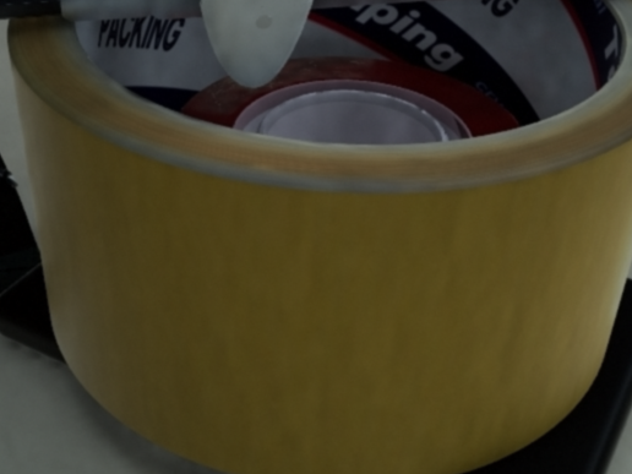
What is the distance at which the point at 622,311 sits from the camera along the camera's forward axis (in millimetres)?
165

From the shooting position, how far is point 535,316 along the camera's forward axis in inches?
4.82

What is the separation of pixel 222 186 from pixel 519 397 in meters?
0.051

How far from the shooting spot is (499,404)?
0.425 ft

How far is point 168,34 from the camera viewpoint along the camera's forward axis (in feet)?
0.553

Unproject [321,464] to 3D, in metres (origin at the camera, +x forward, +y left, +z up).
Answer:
(0.129, -0.001, -0.029)

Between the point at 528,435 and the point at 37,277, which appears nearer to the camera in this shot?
the point at 528,435

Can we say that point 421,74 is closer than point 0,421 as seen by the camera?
No

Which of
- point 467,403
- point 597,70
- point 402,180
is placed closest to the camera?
point 402,180

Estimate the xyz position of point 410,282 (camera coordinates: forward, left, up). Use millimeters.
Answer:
(111, -10, -5)

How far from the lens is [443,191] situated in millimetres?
104

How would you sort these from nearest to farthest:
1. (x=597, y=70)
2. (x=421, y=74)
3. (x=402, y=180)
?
(x=402, y=180) < (x=597, y=70) < (x=421, y=74)

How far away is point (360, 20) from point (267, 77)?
0.221ft

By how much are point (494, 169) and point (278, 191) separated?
2.3 centimetres

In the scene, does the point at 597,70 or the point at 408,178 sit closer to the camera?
the point at 408,178

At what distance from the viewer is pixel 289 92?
0.165 m

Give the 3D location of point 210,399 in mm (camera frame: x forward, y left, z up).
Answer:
(126, 13, -20)

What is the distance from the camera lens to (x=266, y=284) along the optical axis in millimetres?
112

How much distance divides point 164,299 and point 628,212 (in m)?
0.058

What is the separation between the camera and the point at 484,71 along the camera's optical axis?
17.6 centimetres

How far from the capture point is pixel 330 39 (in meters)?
0.183

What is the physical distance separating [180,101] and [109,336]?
0.198ft
